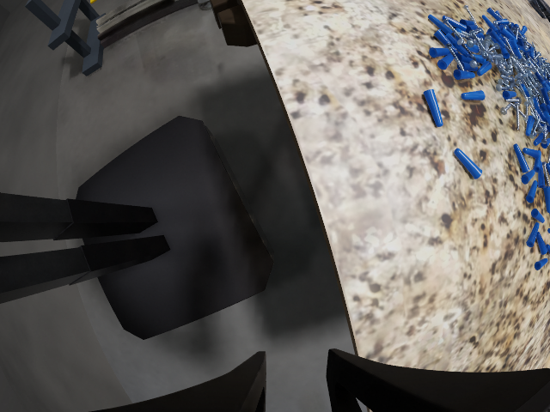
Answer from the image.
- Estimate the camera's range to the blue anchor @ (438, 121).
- The blue anchor @ (438, 121) appears at a camera distance of 5.3 inches.
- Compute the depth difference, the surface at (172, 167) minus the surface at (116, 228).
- The camera's distance to the surface at (172, 167) is greater than its distance to the surface at (116, 228) by 7.2 inches.
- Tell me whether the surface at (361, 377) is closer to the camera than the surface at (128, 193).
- yes
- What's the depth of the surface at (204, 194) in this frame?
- As far as I can tell, the surface at (204, 194) is 26.5 inches from the camera.
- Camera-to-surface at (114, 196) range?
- Relative to the camera, the surface at (114, 196) sits at a depth of 26.6 inches.
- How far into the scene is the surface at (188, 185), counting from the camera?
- From where the picture was taken, the surface at (188, 185) is about 26.6 inches away.
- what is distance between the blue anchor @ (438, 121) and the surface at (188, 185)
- The Euclidean distance from the blue anchor @ (438, 121) to the surface at (188, 185) measures 25.8 inches.
